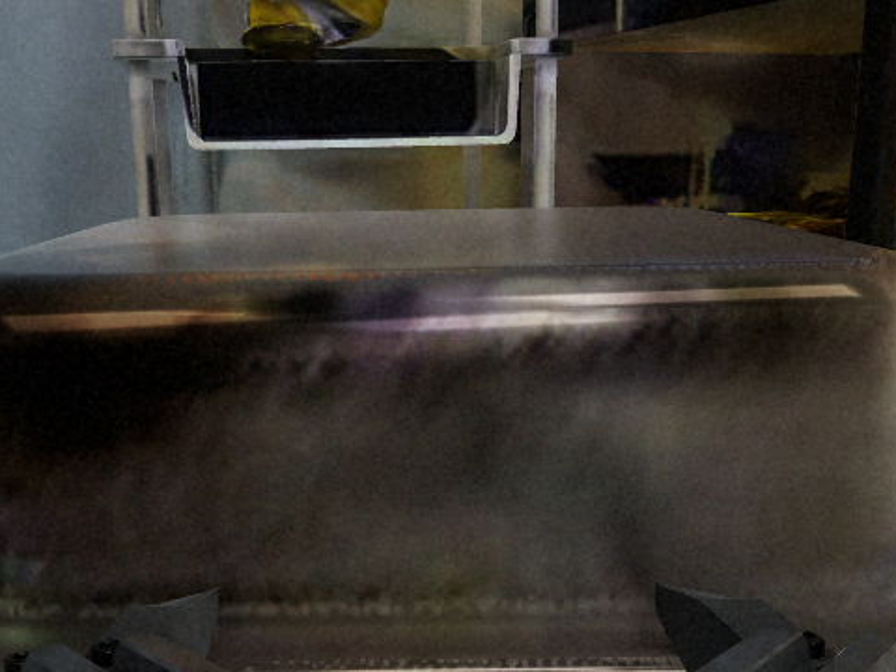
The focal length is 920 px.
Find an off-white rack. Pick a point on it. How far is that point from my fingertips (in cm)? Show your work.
Where the fingertips would meet: pixel (431, 579), depth ≈ 22.9 cm
Off-white rack: pixel (144, 45), depth ≈ 59.7 cm
Ahead = object depth − fingertip depth = 59.7 − 22.9 = 36.8 cm
Right of the fingertips ≈ -16.2 cm
Down from the fingertips ≈ -25.0 cm
Straight-line distance = √(ahead² + right² + down²) = √(36.8² + (-16.2)² + (-25.0)²) = 47.3 cm
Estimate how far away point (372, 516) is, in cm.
21.7
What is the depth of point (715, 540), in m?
0.216
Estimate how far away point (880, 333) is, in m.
0.211
